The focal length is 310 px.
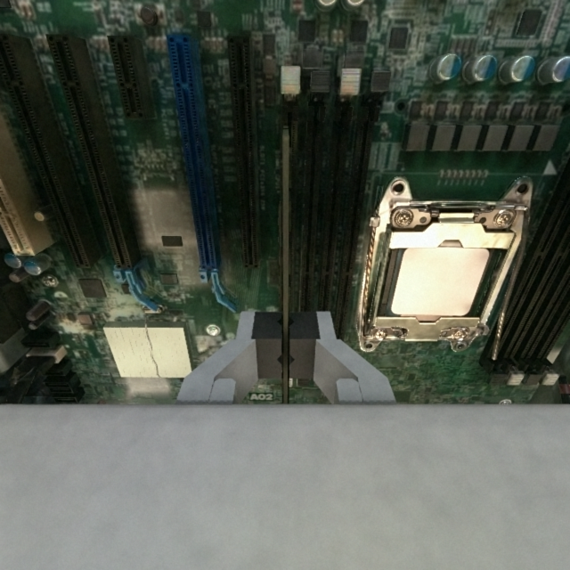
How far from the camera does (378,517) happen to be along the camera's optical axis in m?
0.048

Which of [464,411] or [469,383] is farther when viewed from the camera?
[469,383]

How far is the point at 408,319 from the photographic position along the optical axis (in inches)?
6.77

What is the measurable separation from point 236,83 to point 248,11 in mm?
25

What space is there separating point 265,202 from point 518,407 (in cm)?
11.9

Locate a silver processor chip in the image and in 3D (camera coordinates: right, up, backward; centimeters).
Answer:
[452, 286], at (8.7, -0.1, -16.2)

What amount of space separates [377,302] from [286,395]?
2.99 inches

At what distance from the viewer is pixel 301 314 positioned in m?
0.108

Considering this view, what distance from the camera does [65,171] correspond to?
134mm

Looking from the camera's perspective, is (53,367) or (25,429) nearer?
(25,429)

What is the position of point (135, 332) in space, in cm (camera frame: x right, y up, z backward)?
(-8.6, -2.7, -17.9)

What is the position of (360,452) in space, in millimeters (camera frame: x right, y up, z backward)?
(14, -30, -56)

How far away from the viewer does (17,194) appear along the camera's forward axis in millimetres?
133

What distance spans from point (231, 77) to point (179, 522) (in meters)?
0.128

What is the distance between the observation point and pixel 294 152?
0.131 meters

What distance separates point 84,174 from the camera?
0.140m

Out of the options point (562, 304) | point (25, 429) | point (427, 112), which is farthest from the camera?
point (562, 304)

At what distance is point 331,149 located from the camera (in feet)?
0.427
